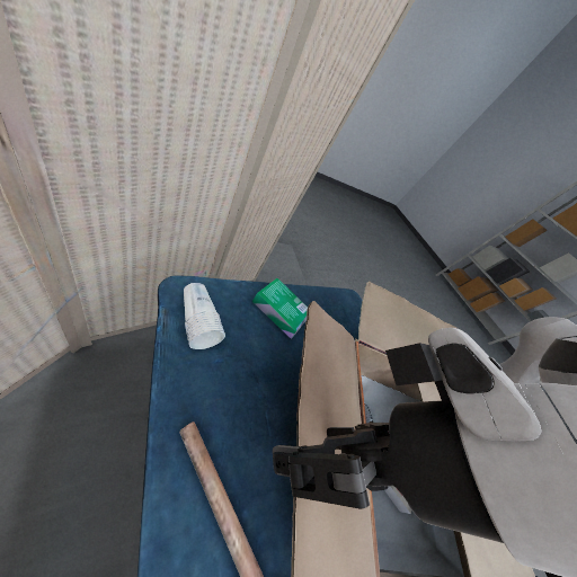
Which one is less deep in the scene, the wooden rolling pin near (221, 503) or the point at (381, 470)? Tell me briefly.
The point at (381, 470) is the nearer one.
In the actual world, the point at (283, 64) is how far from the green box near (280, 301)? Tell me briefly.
About 54.3 cm, straight-line.
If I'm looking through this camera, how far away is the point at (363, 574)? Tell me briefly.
Close to 22.6 cm.
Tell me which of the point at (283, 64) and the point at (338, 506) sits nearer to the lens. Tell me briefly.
The point at (338, 506) is nearer the lens.
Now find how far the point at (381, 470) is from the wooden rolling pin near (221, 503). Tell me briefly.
About 31.6 cm.
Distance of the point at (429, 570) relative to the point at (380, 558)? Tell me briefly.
That's roughly 10.4 cm.
